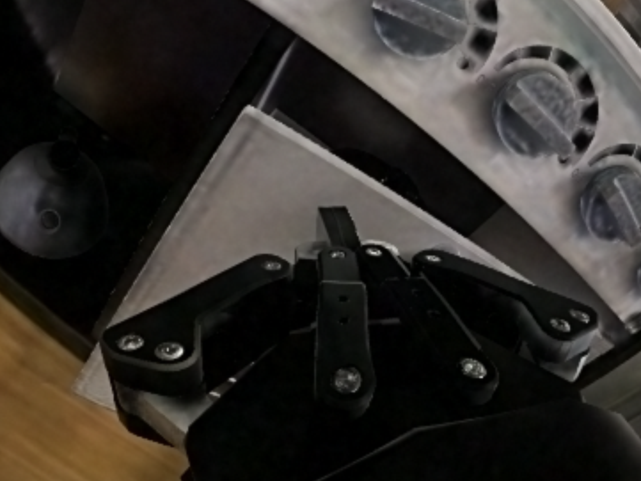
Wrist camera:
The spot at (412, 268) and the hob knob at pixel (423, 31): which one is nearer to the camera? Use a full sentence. Between the spot at (412, 268) and the hob knob at pixel (423, 31), the lens is nearest to the spot at (412, 268).
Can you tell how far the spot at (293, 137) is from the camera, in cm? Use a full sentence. The z-distance from the camera to the spot at (293, 137) is 15.1cm.
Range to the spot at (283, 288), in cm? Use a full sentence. From the viewpoint of this photo, the spot at (283, 288) is 11.8cm away.
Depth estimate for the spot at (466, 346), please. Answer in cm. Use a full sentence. The z-distance from the camera to the spot at (466, 346) is 8.4cm.
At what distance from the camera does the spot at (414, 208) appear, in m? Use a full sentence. Seen from the camera, the spot at (414, 208) lies at a depth of 0.176m.
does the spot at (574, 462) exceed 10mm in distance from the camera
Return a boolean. True
